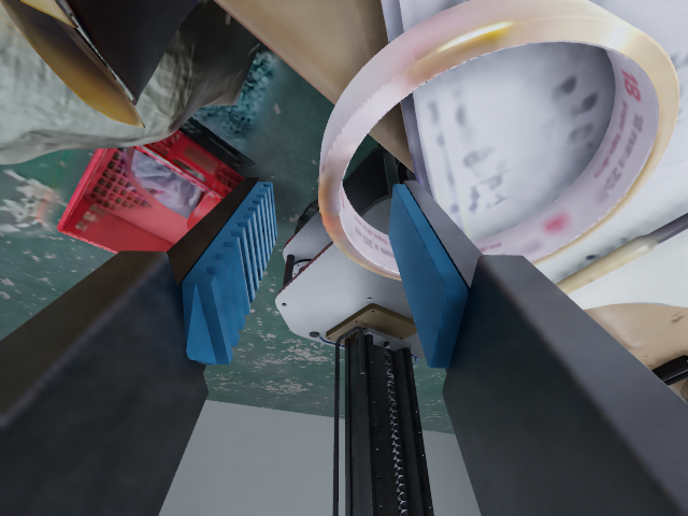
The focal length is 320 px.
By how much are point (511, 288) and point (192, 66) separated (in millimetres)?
503

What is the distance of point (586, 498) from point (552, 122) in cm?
9.5

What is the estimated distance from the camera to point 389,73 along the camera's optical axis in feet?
0.20

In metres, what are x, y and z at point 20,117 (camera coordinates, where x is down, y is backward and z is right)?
(-0.171, -0.384, -0.393)

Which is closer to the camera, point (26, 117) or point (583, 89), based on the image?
point (583, 89)

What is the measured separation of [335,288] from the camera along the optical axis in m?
0.67

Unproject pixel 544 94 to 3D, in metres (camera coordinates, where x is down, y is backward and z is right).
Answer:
(-0.042, -0.081, 0.052)

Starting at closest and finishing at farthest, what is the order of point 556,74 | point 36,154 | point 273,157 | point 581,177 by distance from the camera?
point 556,74 < point 581,177 < point 36,154 < point 273,157

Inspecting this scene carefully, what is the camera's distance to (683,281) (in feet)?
0.47

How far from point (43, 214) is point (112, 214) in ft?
0.79

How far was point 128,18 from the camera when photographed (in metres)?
0.18

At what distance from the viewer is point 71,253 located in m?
1.21

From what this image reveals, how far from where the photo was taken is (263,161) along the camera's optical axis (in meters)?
0.90

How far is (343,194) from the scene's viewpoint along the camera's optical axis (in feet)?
0.33

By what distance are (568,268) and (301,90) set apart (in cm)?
75.9

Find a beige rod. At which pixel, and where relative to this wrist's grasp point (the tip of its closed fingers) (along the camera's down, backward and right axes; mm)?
(572, 284), offset (26, -57, 109)

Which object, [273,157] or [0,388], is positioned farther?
[273,157]

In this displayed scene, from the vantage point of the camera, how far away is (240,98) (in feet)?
2.52
